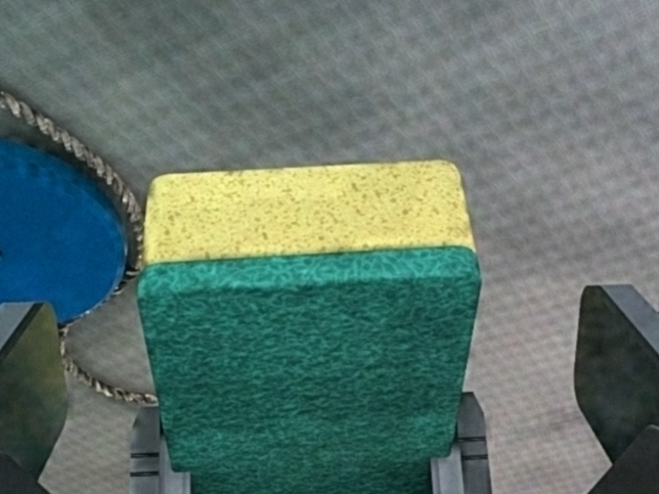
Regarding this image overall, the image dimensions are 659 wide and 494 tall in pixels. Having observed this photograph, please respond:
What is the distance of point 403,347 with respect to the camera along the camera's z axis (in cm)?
15.9

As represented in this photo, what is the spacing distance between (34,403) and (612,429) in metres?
0.09

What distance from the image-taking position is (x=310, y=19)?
0.31 meters

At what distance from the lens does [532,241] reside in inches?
15.60

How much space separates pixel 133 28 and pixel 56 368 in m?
0.19

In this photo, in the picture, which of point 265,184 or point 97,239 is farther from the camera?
point 97,239

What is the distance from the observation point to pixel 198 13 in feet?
0.99

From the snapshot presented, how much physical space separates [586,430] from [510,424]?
0.164 feet

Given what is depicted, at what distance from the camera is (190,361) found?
0.16 metres

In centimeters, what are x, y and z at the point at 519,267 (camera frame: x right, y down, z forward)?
(8.8, 1.0, 40.9)

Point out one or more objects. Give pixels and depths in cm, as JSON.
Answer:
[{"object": "scouring sponge", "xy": [341, 306], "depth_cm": 14.9}]

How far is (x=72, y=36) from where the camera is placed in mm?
307

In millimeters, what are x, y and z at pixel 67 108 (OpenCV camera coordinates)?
(-95, -50, 329)

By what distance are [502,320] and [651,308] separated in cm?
31.2

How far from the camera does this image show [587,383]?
14.2 centimetres

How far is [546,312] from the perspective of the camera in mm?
436
